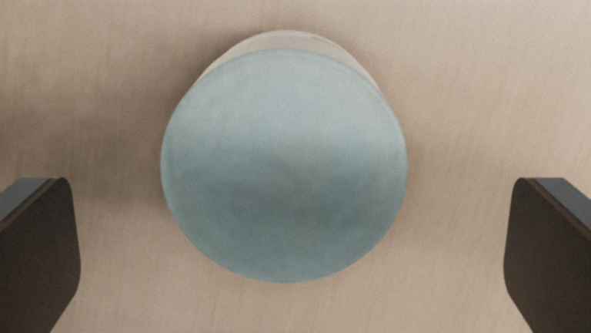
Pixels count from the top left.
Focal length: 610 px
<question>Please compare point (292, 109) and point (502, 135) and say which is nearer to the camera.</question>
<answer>point (292, 109)</answer>
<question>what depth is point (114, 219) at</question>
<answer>roughly 7.2 inches</answer>
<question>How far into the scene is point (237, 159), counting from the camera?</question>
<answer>roughly 5.1 inches</answer>
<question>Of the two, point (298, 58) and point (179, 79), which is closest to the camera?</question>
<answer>point (298, 58)</answer>
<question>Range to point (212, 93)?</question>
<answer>roughly 4.9 inches</answer>
